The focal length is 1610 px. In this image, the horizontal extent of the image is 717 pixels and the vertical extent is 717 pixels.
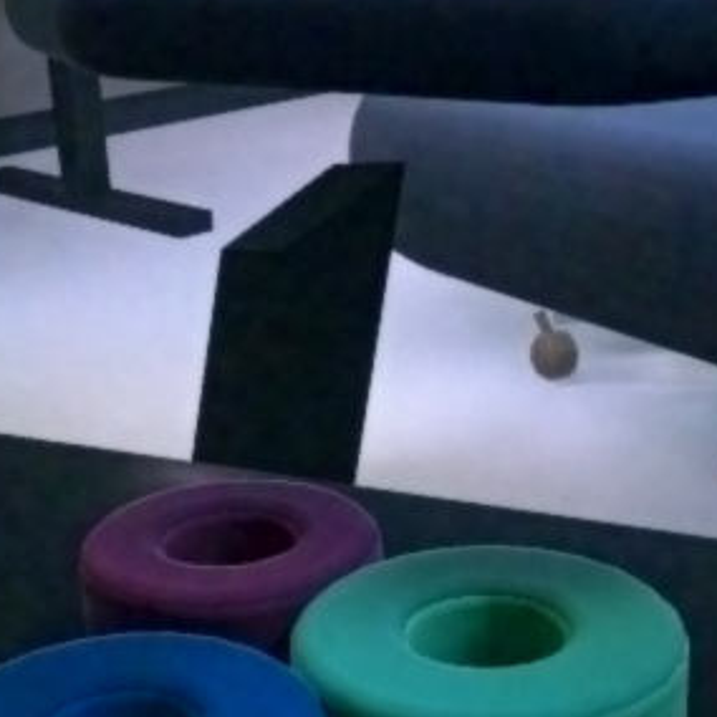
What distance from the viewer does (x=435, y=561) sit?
162 mm

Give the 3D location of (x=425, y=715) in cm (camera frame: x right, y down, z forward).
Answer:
(0.6, 3.0, 13.4)

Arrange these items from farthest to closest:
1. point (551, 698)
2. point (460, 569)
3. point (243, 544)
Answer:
1. point (243, 544)
2. point (460, 569)
3. point (551, 698)

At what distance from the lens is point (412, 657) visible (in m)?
0.143

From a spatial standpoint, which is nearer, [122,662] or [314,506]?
[122,662]

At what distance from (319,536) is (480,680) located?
0.119 feet

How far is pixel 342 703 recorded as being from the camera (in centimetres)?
13.8

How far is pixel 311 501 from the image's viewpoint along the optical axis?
18.0cm

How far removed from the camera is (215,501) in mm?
181

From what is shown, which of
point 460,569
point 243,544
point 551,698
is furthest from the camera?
point 243,544

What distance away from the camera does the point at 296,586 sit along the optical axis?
6.31 inches

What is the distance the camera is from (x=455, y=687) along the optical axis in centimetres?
13.8

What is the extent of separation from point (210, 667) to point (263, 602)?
0.017m

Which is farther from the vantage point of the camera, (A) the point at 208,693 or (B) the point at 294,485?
(B) the point at 294,485

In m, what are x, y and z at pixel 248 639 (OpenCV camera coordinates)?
(-0.011, 0.028, 0.159)

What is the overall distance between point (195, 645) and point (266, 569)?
0.060 ft

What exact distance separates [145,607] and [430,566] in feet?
0.095

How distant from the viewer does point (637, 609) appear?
0.494ft

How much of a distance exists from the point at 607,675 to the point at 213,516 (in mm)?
57

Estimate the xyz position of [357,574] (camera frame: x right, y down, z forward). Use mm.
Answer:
(0, 22, 161)

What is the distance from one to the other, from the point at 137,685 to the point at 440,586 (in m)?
0.033

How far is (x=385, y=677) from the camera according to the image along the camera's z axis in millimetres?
140

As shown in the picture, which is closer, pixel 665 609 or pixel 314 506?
pixel 665 609
